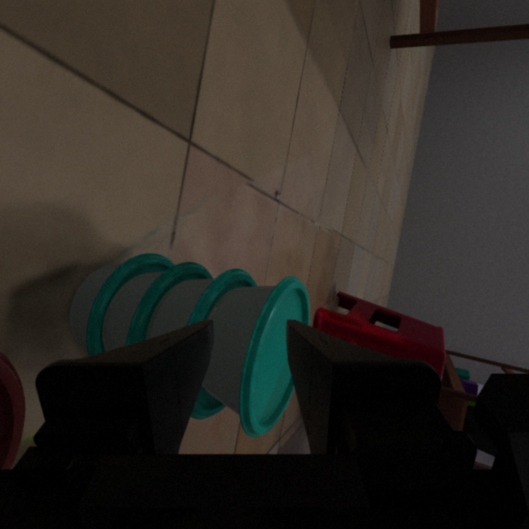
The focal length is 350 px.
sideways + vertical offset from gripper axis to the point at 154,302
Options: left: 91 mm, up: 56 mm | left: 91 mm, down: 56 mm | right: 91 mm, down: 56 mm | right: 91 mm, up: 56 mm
left: 91 mm, down: 56 mm
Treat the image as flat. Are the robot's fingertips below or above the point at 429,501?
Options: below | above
above
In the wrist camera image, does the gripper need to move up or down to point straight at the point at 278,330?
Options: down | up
down
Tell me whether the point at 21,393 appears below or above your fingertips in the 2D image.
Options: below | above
below
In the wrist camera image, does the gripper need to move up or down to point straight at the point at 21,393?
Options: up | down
down
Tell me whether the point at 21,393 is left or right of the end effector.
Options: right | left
left
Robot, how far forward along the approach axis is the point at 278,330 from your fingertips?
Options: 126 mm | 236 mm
126 mm
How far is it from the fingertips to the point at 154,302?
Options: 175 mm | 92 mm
175 mm
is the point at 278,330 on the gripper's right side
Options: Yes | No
Yes
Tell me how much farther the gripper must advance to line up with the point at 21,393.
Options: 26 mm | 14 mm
26 mm
